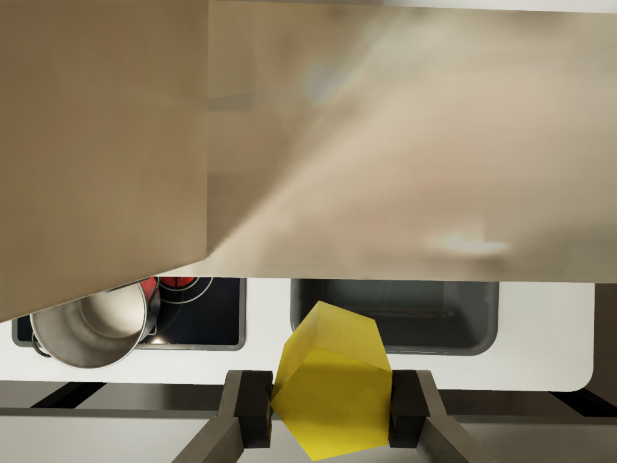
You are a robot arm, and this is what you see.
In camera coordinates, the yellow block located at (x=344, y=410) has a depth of 10.5 centimeters.
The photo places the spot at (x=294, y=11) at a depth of 13.1 centimeters.
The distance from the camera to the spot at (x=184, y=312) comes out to 39.5 centimeters.
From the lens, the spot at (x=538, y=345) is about 39.6 centimeters away.
